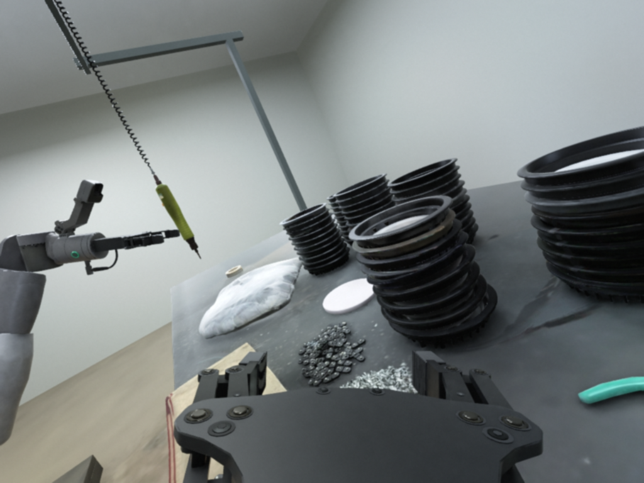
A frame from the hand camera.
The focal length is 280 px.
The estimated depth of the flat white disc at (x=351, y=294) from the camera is 22.0 in.
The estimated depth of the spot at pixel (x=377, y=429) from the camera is 2.6 in.
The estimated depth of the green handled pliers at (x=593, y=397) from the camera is 8.6 in.
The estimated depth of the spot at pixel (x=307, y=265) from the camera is 29.6 in.
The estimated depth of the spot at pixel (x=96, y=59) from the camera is 55.7 in.
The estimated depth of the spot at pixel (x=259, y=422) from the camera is 2.7 in.
